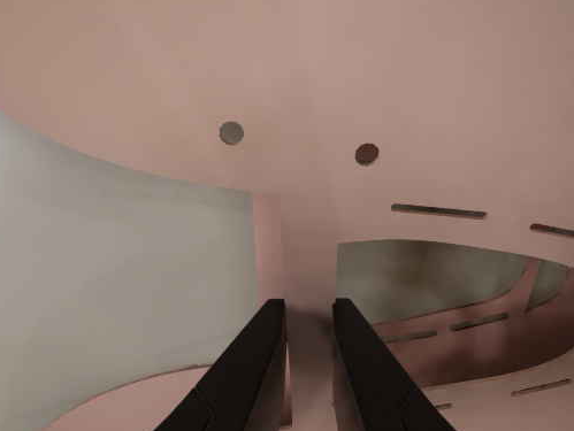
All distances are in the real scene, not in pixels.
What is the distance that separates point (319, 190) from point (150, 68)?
1.46 inches

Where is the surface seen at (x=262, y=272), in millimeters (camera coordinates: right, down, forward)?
(-6, 16, 142)

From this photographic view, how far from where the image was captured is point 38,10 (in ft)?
0.28

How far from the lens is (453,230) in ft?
0.33

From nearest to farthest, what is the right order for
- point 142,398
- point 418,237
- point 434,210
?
point 418,237, point 434,210, point 142,398

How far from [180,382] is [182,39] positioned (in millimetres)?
109

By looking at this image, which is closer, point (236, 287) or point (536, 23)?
point (536, 23)

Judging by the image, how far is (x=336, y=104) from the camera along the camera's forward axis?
0.295ft

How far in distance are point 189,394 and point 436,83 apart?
0.07m

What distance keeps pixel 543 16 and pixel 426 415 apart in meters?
0.07

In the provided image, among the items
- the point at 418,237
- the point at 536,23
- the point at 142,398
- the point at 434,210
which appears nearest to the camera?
the point at 536,23

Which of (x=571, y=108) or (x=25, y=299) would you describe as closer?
(x=571, y=108)

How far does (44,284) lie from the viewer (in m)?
0.15

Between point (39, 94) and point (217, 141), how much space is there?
0.03 m

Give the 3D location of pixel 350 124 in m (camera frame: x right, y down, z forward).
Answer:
(0.011, -0.016, 0.092)

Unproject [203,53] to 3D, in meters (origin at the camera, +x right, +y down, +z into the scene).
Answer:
(-0.014, -0.027, 0.087)

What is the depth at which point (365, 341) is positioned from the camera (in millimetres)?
97

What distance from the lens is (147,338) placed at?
0.507 ft

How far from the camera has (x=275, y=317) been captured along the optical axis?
10.7 cm

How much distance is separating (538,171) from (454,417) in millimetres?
69

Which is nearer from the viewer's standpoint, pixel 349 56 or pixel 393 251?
pixel 349 56

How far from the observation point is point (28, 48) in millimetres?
89

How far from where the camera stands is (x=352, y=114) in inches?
3.57
